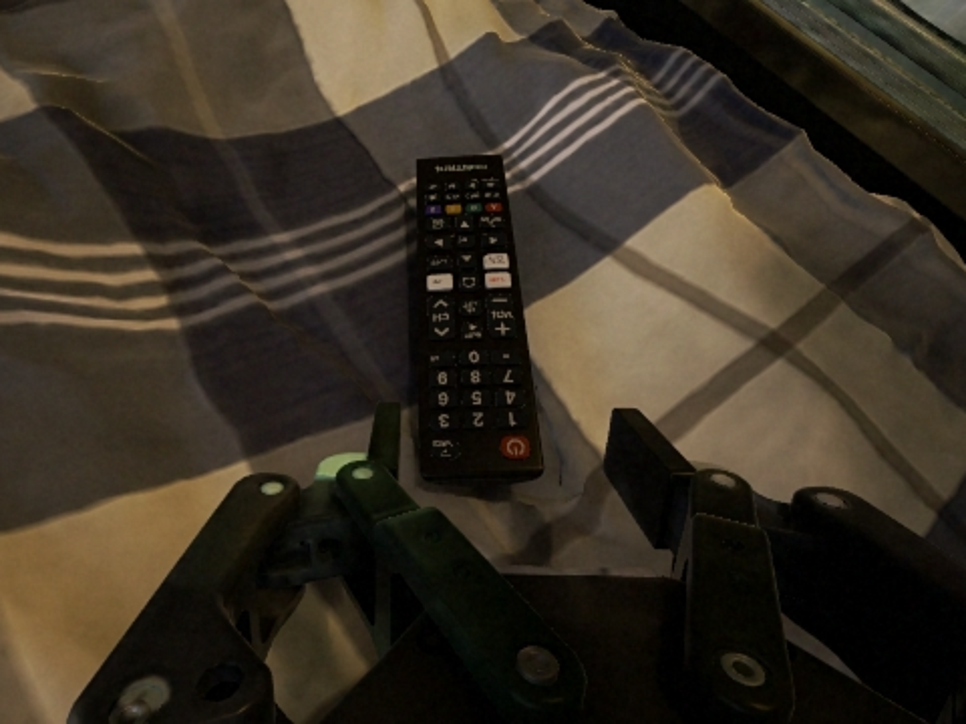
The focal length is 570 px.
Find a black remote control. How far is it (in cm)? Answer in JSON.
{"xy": [473, 220], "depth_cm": 25.0}
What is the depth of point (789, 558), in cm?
11.6
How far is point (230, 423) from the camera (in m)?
0.188
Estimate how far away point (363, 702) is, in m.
0.073
